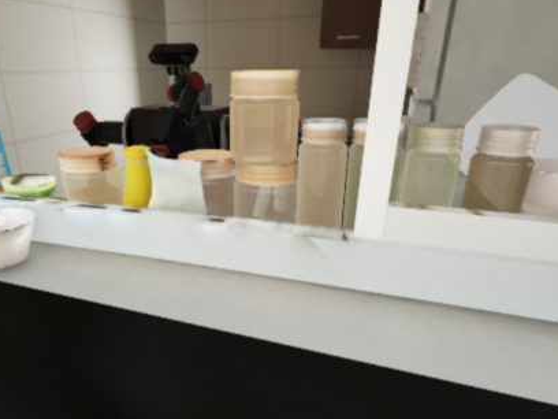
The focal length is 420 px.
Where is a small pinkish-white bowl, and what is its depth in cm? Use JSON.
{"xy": [15, 232], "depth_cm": 40.4}
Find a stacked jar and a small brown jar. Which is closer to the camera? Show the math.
Stacked jar: at (253, 92), depth ≈ 35.7 cm
Small brown jar: at (488, 170), depth ≈ 31.9 cm
Comparison: 31.9 < 35.7
Answer: small brown jar
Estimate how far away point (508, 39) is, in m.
1.26
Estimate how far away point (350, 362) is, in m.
0.29
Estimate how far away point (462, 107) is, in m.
1.37
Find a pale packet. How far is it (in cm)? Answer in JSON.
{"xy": [181, 177], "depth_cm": 41.9}
